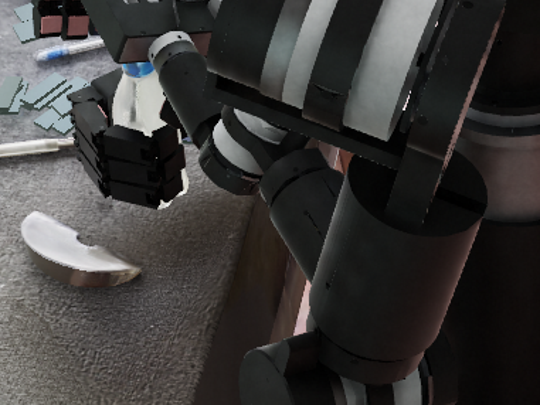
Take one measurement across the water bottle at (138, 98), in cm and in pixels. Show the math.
True size ≈ 5.8 cm
Edge pixels: (137, 78), (140, 130)
Apparent size = sqrt((140 - 137)^2 + (130 - 78)^2) = 52 px
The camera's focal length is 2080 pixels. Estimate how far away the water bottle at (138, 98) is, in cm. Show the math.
Depth = focal length * true size / apparent size = 2080 * 5.8 / 52 = 232.0 cm
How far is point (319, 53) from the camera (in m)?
1.435
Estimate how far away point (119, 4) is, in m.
2.034
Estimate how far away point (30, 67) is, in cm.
266.3
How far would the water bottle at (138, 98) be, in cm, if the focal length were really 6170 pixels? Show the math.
Depth = focal length * true size / apparent size = 6170 * 5.8 / 52 = 688.2 cm
